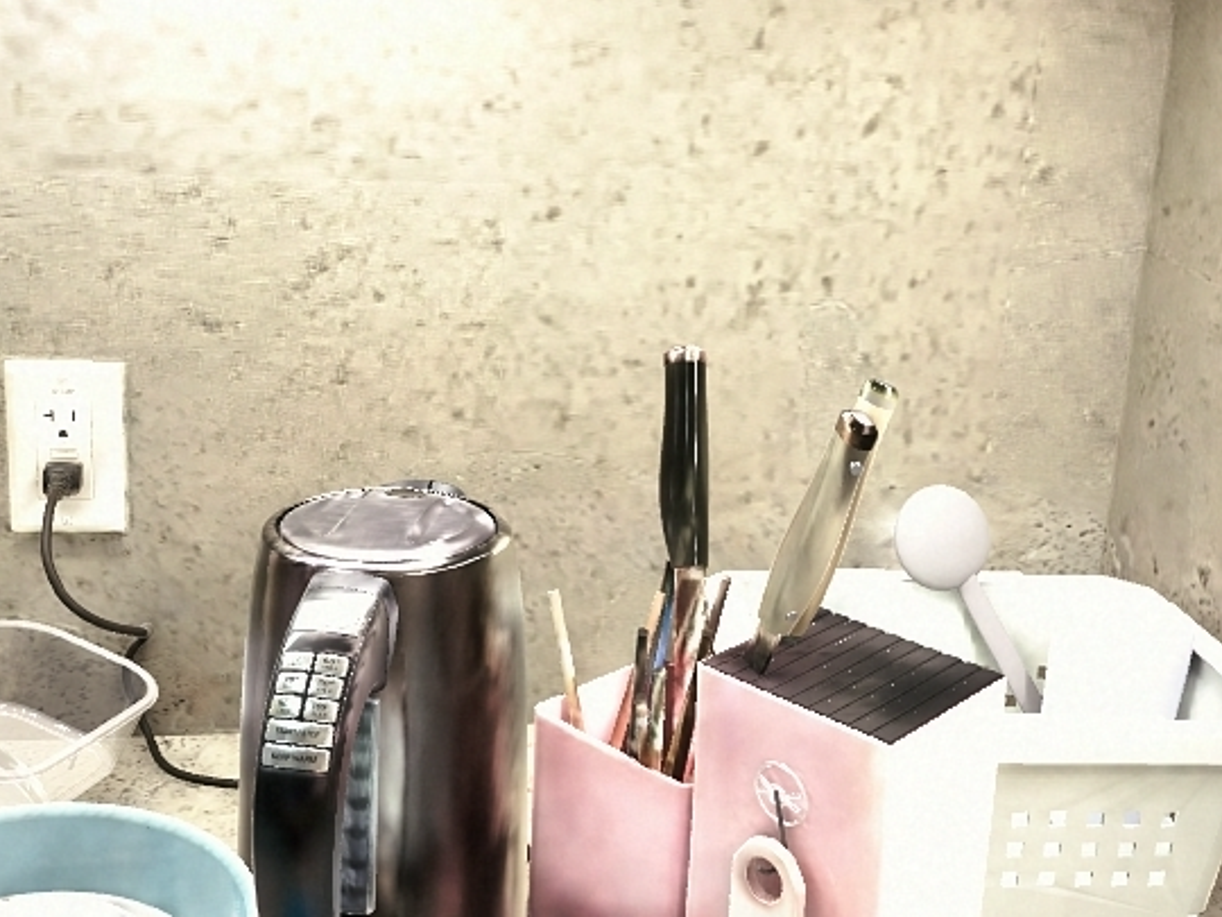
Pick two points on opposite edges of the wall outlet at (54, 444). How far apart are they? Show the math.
Actual size: about 6.9 cm
Endpoints: (9, 446), (121, 443)
Size in pixels = sqrt((121 - 9)^2 + (446 - 443)^2) = 112 px
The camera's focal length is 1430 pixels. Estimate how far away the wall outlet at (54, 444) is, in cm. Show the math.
Depth = focal length * actual size / size in pixels = 1430 * 6.9 / 112 = 88.1 cm
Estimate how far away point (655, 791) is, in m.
0.62
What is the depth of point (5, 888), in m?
0.70
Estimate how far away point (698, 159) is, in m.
0.94
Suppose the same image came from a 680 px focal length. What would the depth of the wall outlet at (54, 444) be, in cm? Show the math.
Depth = focal length * actual size / size in pixels = 680 * 6.9 / 112 = 41.9 cm
